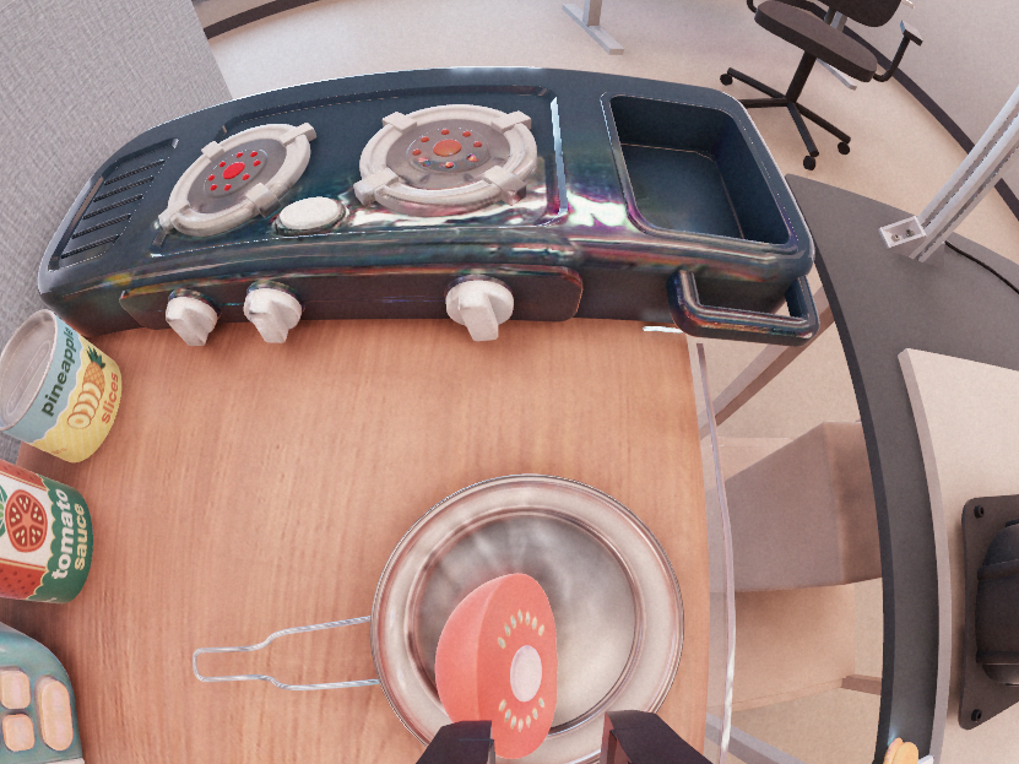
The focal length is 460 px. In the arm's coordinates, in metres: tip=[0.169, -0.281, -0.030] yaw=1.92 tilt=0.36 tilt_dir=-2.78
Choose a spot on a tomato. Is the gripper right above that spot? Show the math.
Tomato: pixel (494, 665)
Spot straight below the gripper: (537, 706)
Error right in the image ≈ -0.014 m
Error up in the image ≈ 0.018 m
Image right, in the arm's axes = (cos(yaw), sin(yaw)) = (cos(1.92), sin(1.92)) = (-0.342, 0.940)
Image up, in the arm's axes = (-sin(yaw), cos(yaw)) = (-0.940, -0.342)
Move = error right * image right + error up * image up = -0.014 * (-0.342, 0.940) + 0.018 * (-0.940, -0.342) = (-0.012, -0.019) m
Goal = tip + move = (0.169, -0.281) + (-0.012, -0.019) = (0.157, -0.300) m
Length of the move = sqrt((-0.012)^2 + (-0.019)^2) = 0.022 m
Lined up (within 0.02 m)? 0.022 >= 0.02, so no
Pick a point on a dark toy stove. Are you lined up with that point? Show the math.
Dark toy stove: pixel (313, 188)
Spot straight below the gripper: (537, 706)
Error right in the image ≈ -0.099 m
Error up in the image ≈ 0.204 m
Image right, in the arm's axes = (cos(yaw), sin(yaw)) = (cos(1.92), sin(1.92)) = (-0.342, 0.940)
Image up, in the arm's axes = (-sin(yaw), cos(yaw)) = (-0.940, -0.342)
Move = error right * image right + error up * image up = -0.099 * (-0.342, 0.940) + 0.204 * (-0.940, -0.342) = (-0.158, -0.163) m
Goal = tip + move = (0.169, -0.281) + (-0.158, -0.163) = (0.011, -0.444) m
Length of the move = sqrt((-0.158)^2 + (-0.163)^2) = 0.227 m
Lined up (within 0.02 m)? 0.227 >= 0.02, so no
